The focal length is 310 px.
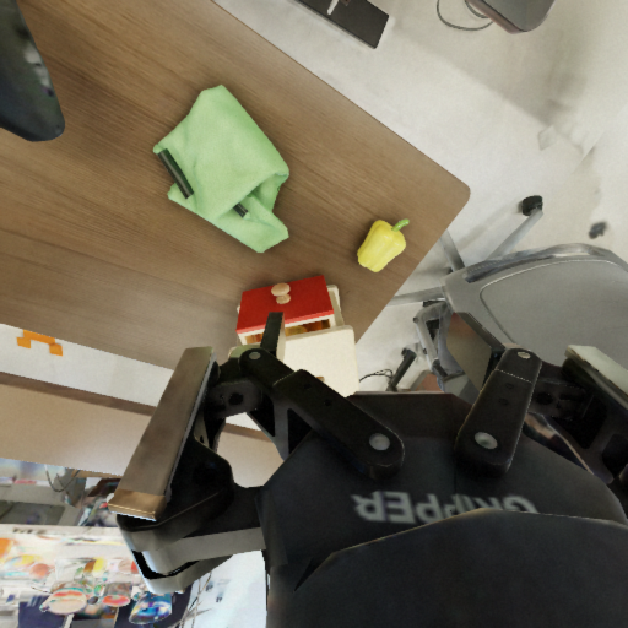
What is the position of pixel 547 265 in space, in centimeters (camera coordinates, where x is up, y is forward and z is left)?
(11.9, 75.5, -57.5)

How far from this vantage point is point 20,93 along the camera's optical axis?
0.21m

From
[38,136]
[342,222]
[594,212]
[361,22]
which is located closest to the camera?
[38,136]

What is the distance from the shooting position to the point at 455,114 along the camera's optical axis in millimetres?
965

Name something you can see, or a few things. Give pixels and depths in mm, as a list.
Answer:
- green cloth (199, 158): 315 mm
- yellow bell pepper (388, 237): 366 mm

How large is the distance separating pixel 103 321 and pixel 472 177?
117.9cm

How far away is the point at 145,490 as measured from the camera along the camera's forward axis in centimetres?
6.3

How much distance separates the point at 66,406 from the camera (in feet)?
1.15

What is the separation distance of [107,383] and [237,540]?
5.481ft

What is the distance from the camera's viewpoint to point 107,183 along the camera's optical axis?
340 mm

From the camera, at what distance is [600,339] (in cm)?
57.5

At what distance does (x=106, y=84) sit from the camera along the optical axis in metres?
0.29

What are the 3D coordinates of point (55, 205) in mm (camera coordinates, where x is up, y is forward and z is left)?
(123, 347, 291)

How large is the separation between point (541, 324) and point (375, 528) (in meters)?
0.75

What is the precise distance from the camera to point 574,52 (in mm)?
908

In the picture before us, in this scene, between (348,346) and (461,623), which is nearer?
(461,623)

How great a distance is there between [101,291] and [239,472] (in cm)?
32.8

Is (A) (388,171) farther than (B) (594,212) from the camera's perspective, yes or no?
No
